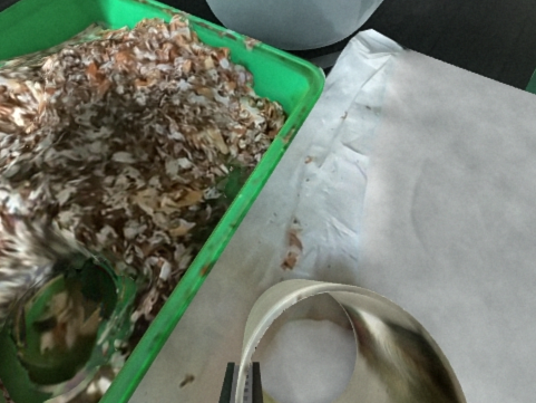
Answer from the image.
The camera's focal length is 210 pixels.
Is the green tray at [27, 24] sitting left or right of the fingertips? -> left
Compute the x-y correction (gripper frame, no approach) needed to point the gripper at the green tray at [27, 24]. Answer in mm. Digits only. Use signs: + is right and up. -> -271, 316
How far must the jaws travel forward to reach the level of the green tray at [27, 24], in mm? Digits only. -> 123
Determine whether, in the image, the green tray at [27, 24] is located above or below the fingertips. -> above
